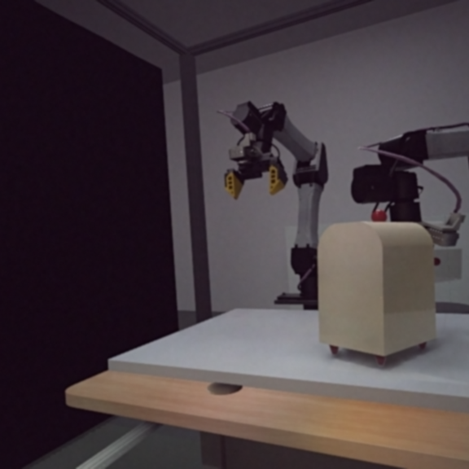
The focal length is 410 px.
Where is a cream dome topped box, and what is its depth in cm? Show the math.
Position in the image: (359, 268)
Opposite edges: (355, 350), (404, 222)
Size in the image = sqrt((404 - 355)^2 + (350 - 222)^2) = 137 px
Actual size ≈ 22.1 cm
Distance = focal length * actual size / size in the image = 410 * 22.1 / 137 = 66.1 cm
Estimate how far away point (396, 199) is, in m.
0.79
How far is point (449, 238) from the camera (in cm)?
69.9
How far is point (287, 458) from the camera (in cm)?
78.8
